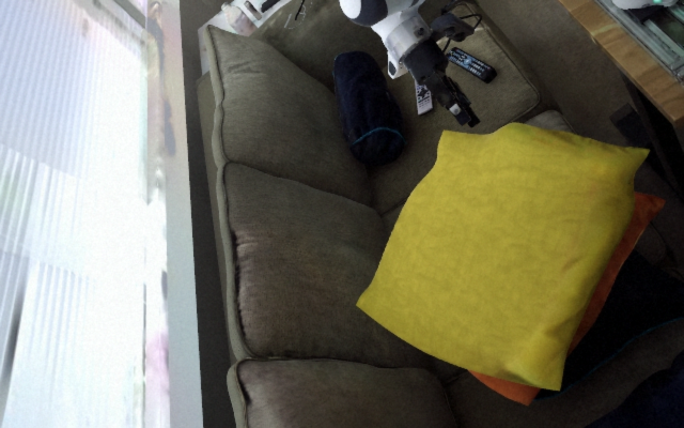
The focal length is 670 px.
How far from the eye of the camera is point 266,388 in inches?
48.58

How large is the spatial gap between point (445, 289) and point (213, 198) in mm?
921

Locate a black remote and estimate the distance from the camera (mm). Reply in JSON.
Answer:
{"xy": [486, 76], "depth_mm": 1899}

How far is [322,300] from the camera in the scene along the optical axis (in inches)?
56.83

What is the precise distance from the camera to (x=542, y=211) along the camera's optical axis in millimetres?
1141

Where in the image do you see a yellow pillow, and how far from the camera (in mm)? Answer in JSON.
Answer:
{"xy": [452, 268], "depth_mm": 1221}

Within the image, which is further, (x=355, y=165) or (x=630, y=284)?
(x=355, y=165)

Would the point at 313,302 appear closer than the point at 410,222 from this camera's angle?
No

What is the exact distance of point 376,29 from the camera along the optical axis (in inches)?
50.96

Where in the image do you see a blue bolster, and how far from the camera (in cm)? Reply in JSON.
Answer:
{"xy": [376, 112], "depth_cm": 195.9}

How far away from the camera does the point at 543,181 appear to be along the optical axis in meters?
1.135

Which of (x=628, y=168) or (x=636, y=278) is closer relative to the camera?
(x=628, y=168)

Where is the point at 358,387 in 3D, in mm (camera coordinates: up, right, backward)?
(-334, 32, -1295)

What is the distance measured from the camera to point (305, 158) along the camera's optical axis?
1.839 metres

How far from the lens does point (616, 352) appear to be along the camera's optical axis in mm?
1270

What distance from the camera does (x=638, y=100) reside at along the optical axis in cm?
151.9

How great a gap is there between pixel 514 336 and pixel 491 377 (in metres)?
0.113

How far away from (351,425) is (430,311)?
0.811 feet

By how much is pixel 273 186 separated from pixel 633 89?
86.5 cm

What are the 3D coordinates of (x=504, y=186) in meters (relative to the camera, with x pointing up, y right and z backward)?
(0.048, 0.286, -1.184)
